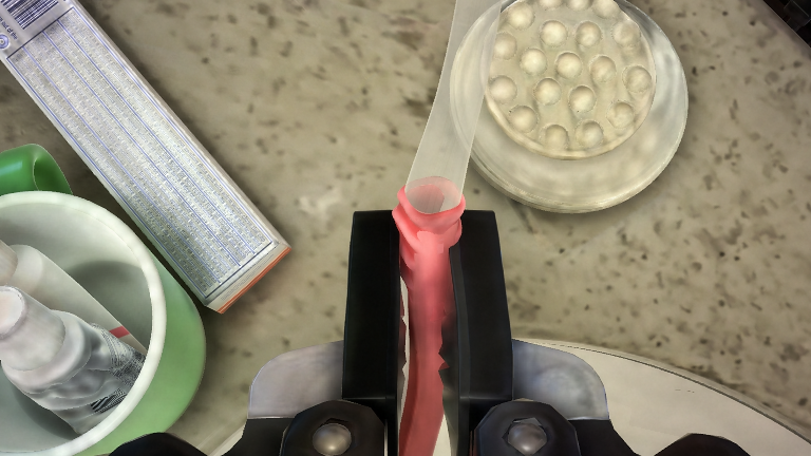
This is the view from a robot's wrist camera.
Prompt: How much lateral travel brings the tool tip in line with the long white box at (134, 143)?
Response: Left: 9.8 cm.

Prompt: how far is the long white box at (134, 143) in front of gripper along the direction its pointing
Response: Approx. 16.0 cm.

